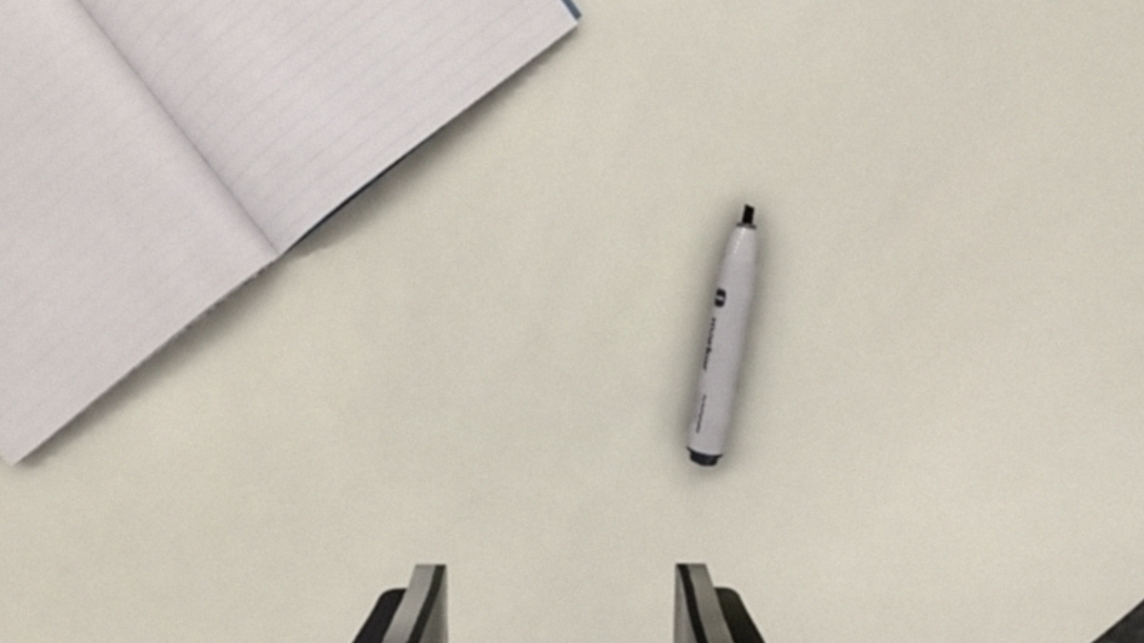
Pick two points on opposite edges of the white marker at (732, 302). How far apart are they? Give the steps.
True span ≈ 12.1 cm
Opposite edges: (702, 466), (751, 206)
Span in the image = √((751 − 702)² + (466 − 206)²) = 265 px
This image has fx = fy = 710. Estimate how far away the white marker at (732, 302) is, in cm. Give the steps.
Depth = focal length × true span ÷ span in the image = 710 × 12.1 ÷ 265 = 32.4 cm
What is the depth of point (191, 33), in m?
0.311
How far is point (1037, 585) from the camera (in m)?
0.352
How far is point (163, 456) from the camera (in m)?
0.357
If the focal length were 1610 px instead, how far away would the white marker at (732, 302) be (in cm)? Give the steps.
Depth = focal length × true span ÷ span in the image = 1610 × 12.1 ÷ 265 = 73.5 cm
